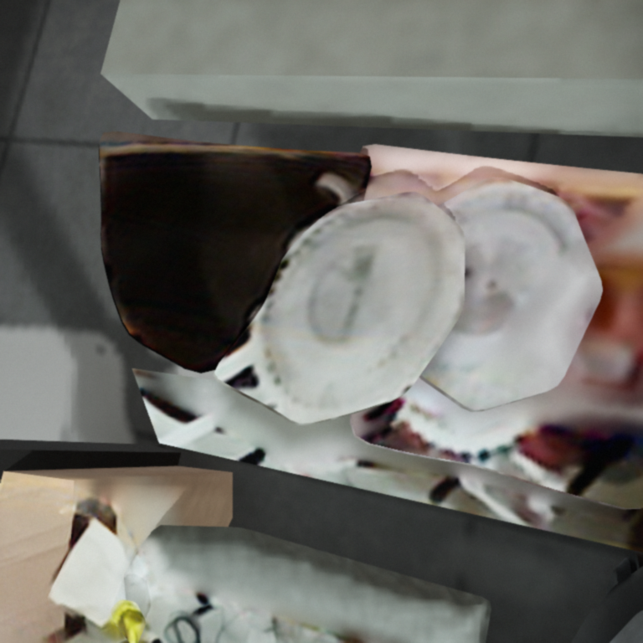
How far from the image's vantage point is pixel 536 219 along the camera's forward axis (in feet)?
0.650

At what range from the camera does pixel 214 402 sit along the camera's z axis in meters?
0.253

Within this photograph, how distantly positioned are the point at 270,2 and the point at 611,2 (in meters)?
0.138

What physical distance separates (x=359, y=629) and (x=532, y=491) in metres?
0.363

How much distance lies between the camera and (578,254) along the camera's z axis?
0.634 ft

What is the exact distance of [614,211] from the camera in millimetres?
206

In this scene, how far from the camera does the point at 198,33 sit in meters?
0.292

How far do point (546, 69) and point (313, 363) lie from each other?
0.141 m

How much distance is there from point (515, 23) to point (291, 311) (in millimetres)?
144

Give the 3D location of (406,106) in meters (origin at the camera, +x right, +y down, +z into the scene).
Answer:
(0.037, -0.093, 0.280)

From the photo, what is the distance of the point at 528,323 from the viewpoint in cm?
19.1

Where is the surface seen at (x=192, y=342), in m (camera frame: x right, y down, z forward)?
(-0.044, 0.007, 0.219)

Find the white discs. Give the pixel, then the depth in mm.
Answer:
(375, 316), 194 mm

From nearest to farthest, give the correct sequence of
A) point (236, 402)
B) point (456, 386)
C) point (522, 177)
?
point (456, 386)
point (522, 177)
point (236, 402)

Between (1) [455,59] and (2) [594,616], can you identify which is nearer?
(1) [455,59]

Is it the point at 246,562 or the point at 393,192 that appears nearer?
the point at 393,192

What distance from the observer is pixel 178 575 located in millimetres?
590

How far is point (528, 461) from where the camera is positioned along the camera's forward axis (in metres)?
0.203
